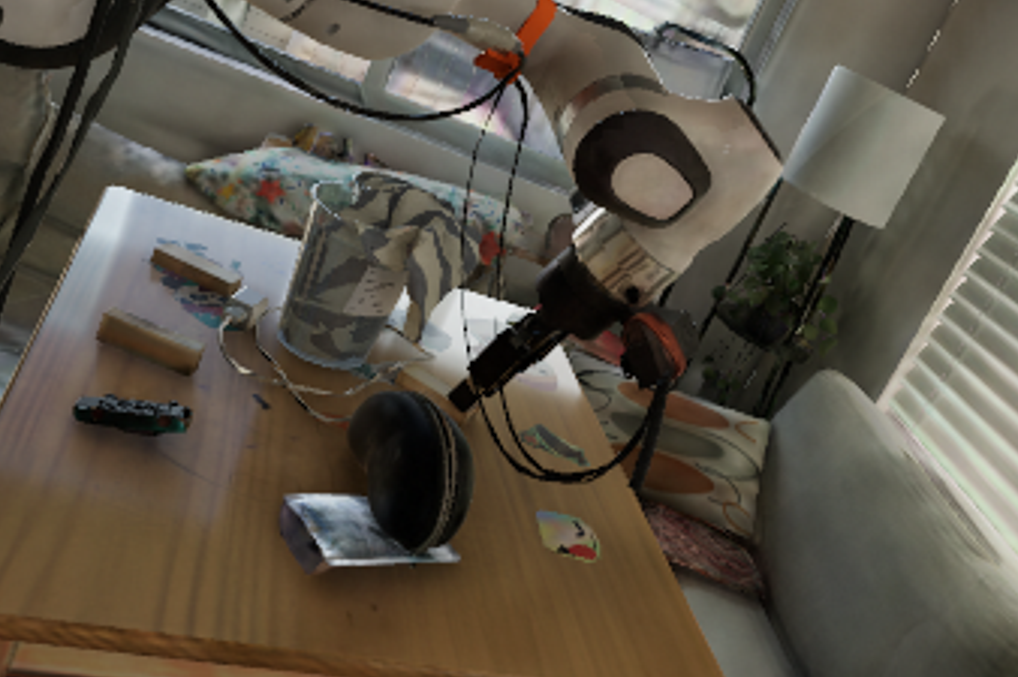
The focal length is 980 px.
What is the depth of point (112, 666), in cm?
56.9
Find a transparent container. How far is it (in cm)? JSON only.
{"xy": [362, 290], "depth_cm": 83.3}
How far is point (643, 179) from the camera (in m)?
0.713
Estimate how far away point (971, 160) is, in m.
2.225
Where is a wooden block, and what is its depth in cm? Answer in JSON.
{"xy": [188, 359], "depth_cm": 74.8}
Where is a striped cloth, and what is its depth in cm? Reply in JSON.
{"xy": [414, 233], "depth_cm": 81.2}
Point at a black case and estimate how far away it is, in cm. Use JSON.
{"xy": [411, 428], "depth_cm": 67.5}
